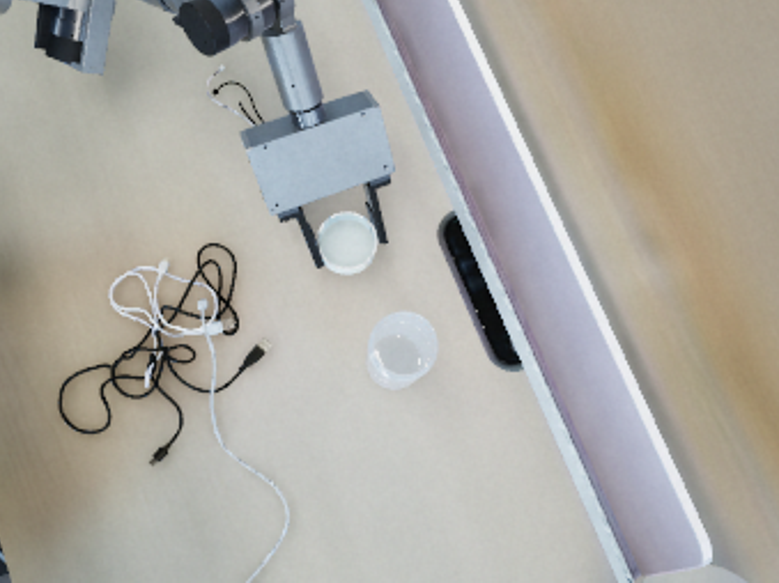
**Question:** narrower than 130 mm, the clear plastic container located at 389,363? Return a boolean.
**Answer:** True

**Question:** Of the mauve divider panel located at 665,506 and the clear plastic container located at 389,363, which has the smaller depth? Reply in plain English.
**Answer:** The mauve divider panel is closer to the camera.

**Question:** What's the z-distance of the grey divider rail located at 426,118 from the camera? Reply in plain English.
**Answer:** About 917 mm.

